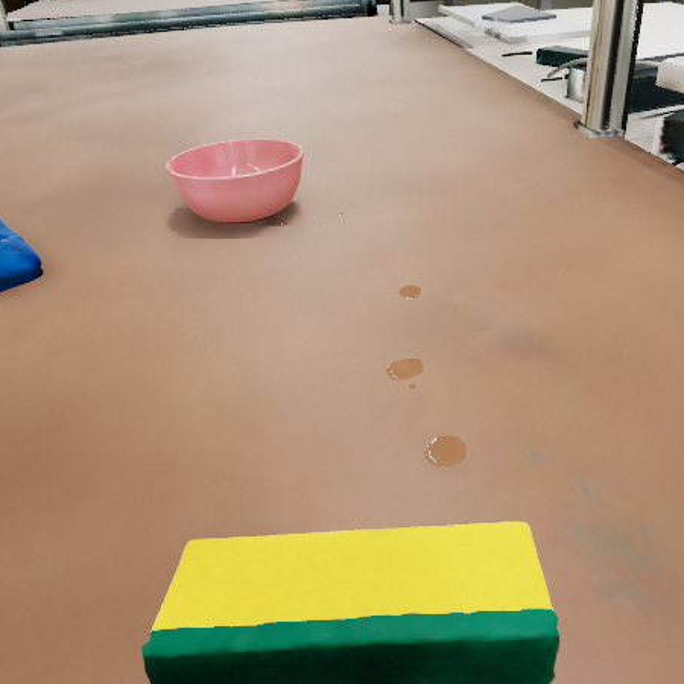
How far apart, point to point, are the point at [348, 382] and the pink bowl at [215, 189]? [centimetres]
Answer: Approx. 30.4cm.
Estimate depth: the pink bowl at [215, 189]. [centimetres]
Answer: Approx. 69.8cm.
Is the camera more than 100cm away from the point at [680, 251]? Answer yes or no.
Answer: No.
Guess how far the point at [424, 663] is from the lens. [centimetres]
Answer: Approx. 10.9cm.
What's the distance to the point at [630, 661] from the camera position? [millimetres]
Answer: Approx. 271mm.
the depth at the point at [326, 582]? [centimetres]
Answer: Approx. 12.1cm.
